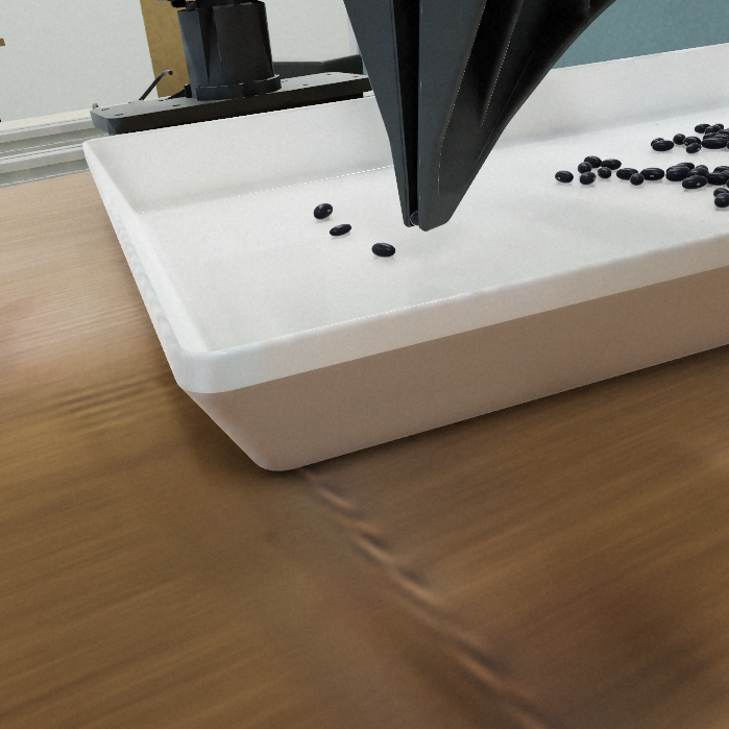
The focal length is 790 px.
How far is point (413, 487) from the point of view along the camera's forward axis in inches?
6.00

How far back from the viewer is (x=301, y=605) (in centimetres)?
12.6

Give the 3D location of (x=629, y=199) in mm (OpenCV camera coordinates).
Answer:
(102, -63, 304)

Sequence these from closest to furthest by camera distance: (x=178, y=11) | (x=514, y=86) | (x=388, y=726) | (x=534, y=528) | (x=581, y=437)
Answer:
1. (x=388, y=726)
2. (x=534, y=528)
3. (x=581, y=437)
4. (x=514, y=86)
5. (x=178, y=11)

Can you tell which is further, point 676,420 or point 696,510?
point 676,420

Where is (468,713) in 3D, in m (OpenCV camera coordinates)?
(0.014, 0.047, 0.106)

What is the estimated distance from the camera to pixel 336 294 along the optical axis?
0.789 feet

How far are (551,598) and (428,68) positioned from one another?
159 mm

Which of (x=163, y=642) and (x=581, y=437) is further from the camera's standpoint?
(x=581, y=437)

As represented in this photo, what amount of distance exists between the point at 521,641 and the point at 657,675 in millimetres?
19

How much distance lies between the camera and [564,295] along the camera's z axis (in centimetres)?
15.4

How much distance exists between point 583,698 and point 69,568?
0.089 meters

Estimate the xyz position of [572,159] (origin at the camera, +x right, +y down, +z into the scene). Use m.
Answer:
(0.097, -0.096, 0.371)

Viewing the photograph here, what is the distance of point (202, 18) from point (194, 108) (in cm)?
6.0

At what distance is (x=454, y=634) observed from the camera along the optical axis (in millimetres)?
118

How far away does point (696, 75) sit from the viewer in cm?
44.2

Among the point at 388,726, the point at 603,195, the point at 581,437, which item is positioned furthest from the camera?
the point at 603,195

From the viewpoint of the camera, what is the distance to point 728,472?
5.84 inches

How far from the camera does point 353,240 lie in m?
0.288

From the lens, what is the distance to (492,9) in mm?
229

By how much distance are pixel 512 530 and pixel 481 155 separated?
0.495 feet

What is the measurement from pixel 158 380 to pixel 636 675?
0.138 m

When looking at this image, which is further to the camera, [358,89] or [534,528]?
[358,89]
